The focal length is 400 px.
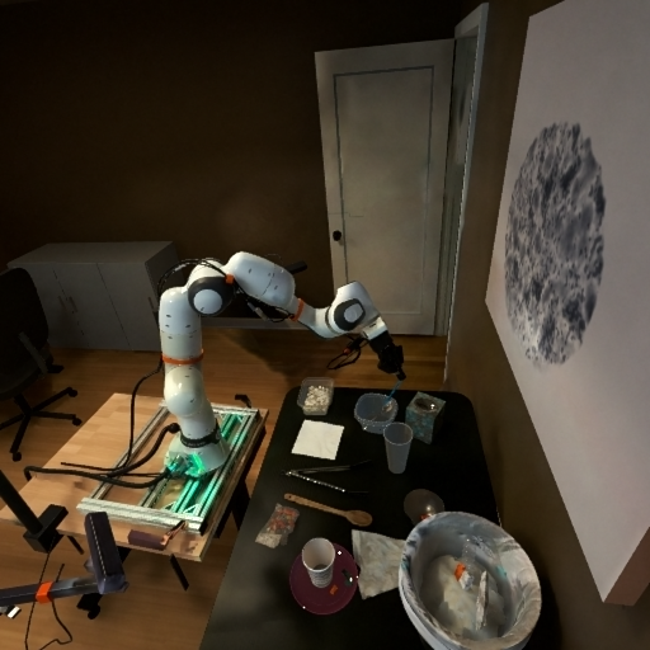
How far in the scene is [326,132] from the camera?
2629 millimetres

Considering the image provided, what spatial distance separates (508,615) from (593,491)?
0.48m

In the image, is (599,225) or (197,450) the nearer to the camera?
(599,225)

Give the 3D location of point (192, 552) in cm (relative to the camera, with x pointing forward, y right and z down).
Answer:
(114.5, -38.4, 66.0)

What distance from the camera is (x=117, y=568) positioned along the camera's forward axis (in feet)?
2.17

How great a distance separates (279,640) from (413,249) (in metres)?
2.52

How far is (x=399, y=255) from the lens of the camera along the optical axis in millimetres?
3017

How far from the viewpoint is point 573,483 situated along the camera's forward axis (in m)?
0.67

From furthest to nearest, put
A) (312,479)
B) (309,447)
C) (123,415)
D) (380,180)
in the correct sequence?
(380,180) → (123,415) → (309,447) → (312,479)

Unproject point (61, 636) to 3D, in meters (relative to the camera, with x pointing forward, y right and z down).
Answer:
(1.647, -1.097, 1.298)

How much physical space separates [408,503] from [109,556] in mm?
870

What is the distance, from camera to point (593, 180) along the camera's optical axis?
0.62 m

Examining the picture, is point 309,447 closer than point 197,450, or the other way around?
point 197,450

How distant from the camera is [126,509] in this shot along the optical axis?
1249mm

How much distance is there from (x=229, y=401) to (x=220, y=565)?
3.740 ft

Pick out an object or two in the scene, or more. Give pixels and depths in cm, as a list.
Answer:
- translucent candy bag (285, 526): 122.0 cm
- purple plate (320, 604): 105.0 cm
- clear plastic container (375, 403): 162.1 cm

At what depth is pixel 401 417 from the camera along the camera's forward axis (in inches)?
63.44

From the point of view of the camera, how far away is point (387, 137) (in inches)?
102.37
